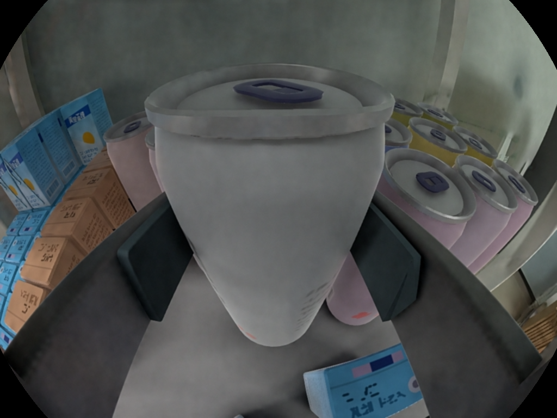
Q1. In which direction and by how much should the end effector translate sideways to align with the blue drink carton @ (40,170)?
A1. 25.5 cm to the left.

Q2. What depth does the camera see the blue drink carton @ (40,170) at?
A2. Around 12.6 cm.

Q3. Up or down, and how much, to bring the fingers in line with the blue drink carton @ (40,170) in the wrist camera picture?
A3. 1.7 cm up.

